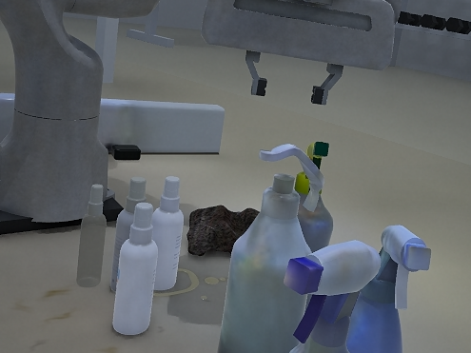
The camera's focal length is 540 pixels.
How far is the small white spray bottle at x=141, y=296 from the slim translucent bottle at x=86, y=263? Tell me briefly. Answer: Around 0.110 m.
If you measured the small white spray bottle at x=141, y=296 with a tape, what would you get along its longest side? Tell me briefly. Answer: I'd put the small white spray bottle at x=141, y=296 at 0.096 m.
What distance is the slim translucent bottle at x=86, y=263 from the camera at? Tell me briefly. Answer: 0.611 m.
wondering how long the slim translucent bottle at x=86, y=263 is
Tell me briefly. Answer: Probably 0.085 m.
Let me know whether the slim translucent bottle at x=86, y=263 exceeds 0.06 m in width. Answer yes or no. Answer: no
